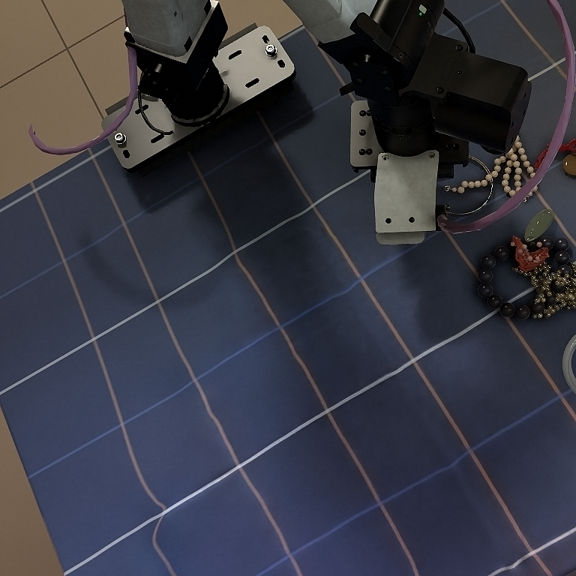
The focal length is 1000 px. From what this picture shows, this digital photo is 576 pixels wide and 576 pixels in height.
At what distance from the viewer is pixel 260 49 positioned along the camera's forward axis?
101.6 centimetres

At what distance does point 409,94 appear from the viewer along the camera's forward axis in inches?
29.67

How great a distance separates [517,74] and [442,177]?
0.164 m

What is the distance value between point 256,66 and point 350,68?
301 mm

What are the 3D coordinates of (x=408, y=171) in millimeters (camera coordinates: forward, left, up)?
(857, -103, 100)

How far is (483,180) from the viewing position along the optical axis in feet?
3.145

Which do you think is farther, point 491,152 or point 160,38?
point 160,38

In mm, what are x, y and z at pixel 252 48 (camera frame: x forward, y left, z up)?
(1018, 36, 243)

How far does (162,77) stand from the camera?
893 millimetres

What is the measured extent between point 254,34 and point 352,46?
0.337 metres

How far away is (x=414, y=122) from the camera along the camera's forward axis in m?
0.806

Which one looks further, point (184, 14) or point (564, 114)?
point (184, 14)

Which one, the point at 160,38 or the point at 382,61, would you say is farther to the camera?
the point at 160,38

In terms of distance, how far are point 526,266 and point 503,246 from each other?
2.8cm

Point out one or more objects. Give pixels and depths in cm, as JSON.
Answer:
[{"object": "beige bead necklace", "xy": [502, 160], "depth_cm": 96.3}, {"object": "white jade bangle", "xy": [571, 382], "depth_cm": 86.9}, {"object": "metallic bead chain", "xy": [558, 274], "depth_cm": 90.3}, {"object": "dark bead bracelet", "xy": [483, 291], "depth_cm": 91.6}]

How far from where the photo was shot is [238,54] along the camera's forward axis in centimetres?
102.7

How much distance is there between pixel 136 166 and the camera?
1.002 metres

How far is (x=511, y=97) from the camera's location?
0.731 m
